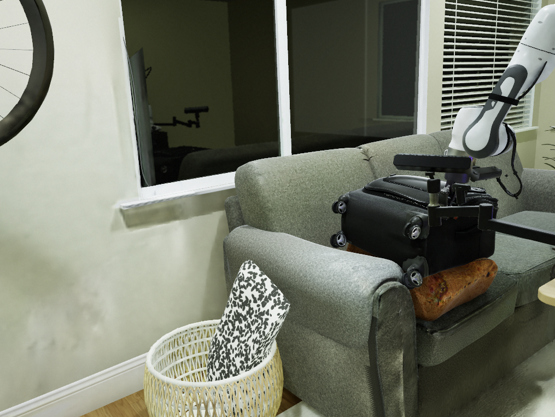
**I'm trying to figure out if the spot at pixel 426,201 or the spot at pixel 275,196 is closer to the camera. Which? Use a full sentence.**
Of the spot at pixel 426,201 and the spot at pixel 275,196, the shallower in depth is the spot at pixel 426,201.

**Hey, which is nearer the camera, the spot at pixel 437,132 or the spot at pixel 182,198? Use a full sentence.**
Looking at the spot at pixel 437,132 and the spot at pixel 182,198, the camera sits closer to the spot at pixel 182,198.

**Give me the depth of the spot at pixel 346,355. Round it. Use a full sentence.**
The distance between the lens and the spot at pixel 346,355 is 5 feet.

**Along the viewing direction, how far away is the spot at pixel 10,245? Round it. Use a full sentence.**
Looking through the camera, the spot at pixel 10,245 is about 6 feet away.

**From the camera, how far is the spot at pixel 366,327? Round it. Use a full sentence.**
The image puts the spot at pixel 366,327 at a depth of 5 feet.

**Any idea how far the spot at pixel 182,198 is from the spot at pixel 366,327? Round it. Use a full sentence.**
The spot at pixel 366,327 lies at a distance from the spot at pixel 182,198 of about 3 feet.

